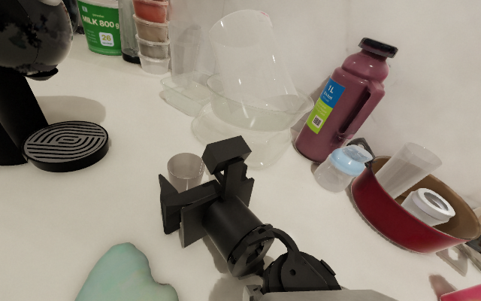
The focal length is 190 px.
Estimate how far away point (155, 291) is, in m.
0.198
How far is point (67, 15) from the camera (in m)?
0.221
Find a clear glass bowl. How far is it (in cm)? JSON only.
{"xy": [288, 118], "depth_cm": 37.5}
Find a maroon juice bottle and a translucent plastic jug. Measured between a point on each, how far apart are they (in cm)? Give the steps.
Maroon juice bottle: at (364, 82), depth ≈ 34.3 cm
Translucent plastic jug: at (249, 73), depth ≈ 34.5 cm
Difference in the image plane ≈ 20.6 cm
Depth difference = 34.5 - 34.3 = 0.2 cm
Straight-line distance = sqrt(difference in the image plane^2 + depth difference^2) = sqrt(20.6^2 + 0.2^2) = 20.6 cm
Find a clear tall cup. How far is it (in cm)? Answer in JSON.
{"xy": [413, 164], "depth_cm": 33.5}
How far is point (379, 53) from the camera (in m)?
0.327
